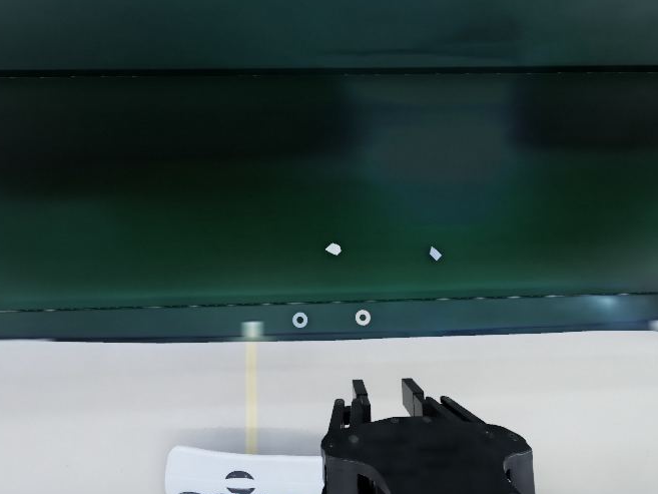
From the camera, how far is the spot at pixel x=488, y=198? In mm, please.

~263 millimetres

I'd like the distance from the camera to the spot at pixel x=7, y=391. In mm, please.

~217 millimetres

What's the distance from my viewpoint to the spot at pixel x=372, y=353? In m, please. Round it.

~0.23 metres

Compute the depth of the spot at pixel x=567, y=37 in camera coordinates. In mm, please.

~277 millimetres

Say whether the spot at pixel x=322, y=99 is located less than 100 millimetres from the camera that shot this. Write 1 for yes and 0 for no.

0

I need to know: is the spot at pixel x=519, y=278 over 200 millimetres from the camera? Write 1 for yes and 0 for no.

1

